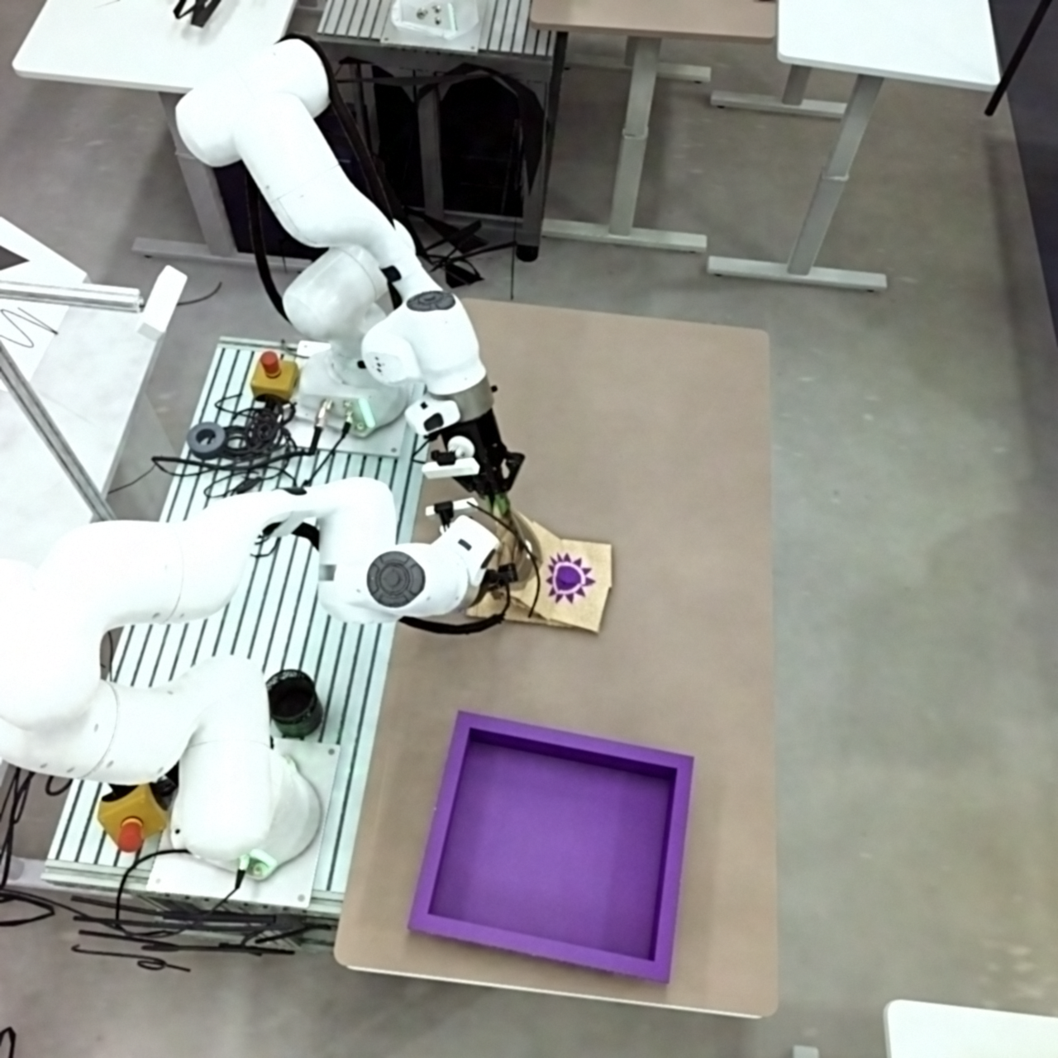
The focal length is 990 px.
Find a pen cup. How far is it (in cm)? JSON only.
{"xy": [296, 705], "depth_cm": 165.4}
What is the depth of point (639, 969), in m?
1.288
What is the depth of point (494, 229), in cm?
300.9
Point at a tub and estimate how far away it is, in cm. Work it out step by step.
Pixel: (516, 881)
Edges: (433, 818), (681, 870)
Size in the image = √((681 − 433)² + (870 − 818)²) = 253 px
Physical size ≈ 34.7 cm
Depth = focal length × physical size / size in the image = 990 × 34.7 / 253 = 135.8 cm
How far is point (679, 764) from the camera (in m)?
1.422
